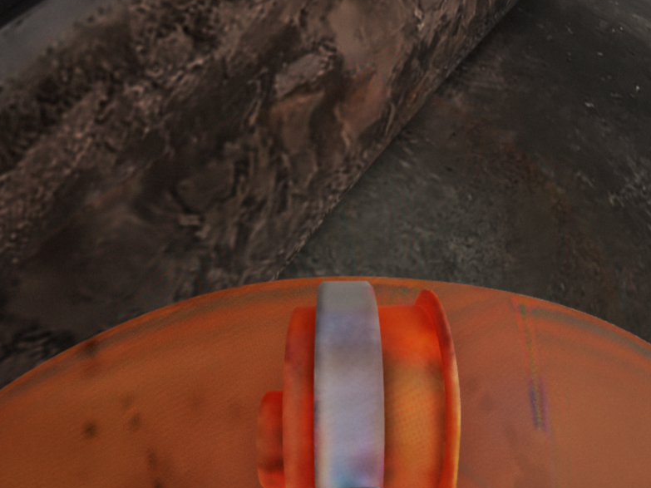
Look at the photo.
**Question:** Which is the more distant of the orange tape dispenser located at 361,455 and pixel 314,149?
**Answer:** pixel 314,149

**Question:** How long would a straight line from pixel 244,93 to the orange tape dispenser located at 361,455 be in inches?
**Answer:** 21.4 in

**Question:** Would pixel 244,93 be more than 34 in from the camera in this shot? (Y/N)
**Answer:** N

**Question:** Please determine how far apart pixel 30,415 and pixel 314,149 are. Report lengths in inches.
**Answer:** 26.6 in

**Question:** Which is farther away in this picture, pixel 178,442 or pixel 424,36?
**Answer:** pixel 424,36

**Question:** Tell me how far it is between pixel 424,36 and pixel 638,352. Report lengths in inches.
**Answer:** 38.4 in

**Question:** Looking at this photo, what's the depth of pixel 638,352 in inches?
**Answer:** 8.3 in

